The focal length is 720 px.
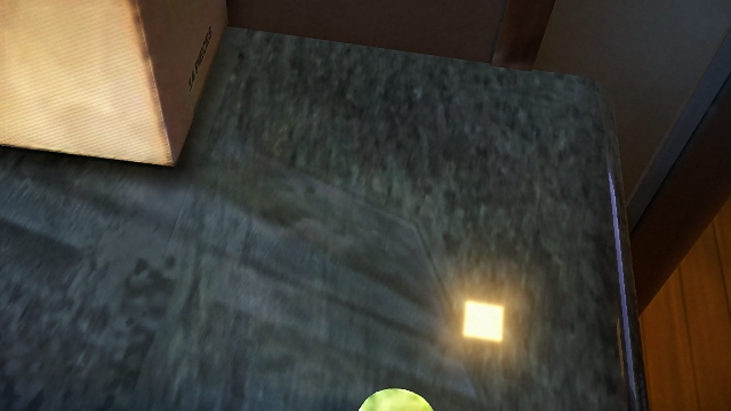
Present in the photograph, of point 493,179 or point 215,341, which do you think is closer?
point 215,341

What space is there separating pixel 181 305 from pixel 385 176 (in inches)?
4.19

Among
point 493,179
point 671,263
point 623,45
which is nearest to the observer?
point 493,179

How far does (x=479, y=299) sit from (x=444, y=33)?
0.15 m

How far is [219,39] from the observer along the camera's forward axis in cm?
36.2

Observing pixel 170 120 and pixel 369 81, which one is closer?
pixel 170 120

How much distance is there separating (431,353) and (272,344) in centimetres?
6.0

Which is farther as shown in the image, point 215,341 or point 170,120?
point 170,120

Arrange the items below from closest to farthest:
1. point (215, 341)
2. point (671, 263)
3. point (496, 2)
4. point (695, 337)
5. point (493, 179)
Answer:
point (215, 341)
point (493, 179)
point (496, 2)
point (671, 263)
point (695, 337)

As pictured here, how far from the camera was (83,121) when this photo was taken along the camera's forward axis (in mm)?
295

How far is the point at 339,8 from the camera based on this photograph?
36.5cm

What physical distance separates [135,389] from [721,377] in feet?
4.18

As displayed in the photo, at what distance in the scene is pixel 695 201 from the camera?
1.673ft

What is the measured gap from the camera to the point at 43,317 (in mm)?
270

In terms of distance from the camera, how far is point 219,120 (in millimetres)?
339

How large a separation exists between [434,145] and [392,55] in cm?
6.5

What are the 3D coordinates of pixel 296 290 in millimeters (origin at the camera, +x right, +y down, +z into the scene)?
(-27, 34, 285)

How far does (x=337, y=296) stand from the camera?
11.21 inches

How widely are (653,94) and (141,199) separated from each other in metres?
0.31

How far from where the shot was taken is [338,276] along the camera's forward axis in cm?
29.0

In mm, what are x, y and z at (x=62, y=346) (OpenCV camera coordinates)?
(-111, 52, 264)

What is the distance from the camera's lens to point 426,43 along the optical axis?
375 millimetres

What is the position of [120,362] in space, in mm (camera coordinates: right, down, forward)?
(-89, 57, 262)
